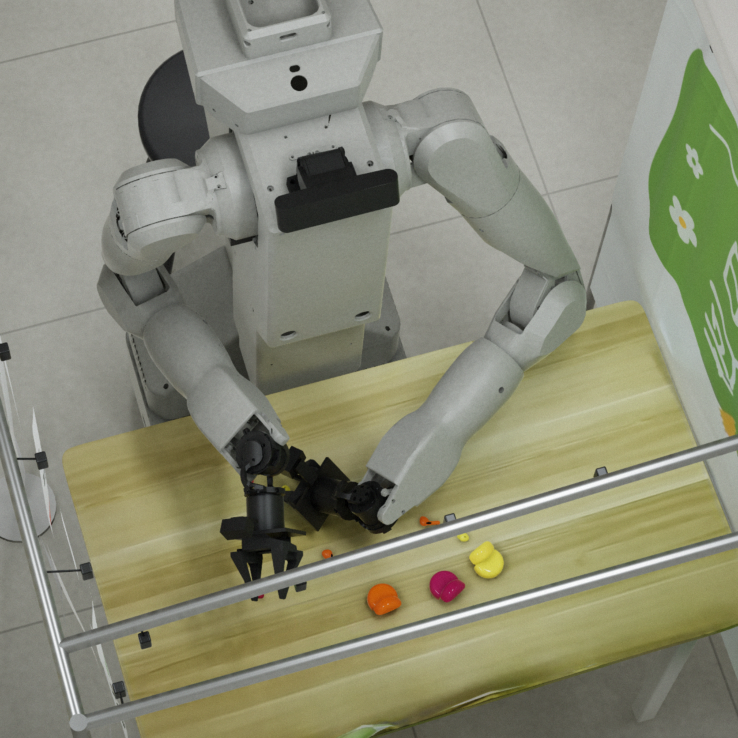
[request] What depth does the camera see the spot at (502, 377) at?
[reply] about 3.98 m
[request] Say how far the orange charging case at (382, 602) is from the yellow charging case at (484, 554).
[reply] about 0.18 m
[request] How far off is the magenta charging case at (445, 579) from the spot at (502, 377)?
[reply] about 0.35 m
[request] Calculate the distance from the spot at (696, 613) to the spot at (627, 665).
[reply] about 0.75 m
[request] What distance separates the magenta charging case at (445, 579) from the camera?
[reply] about 4.06 m
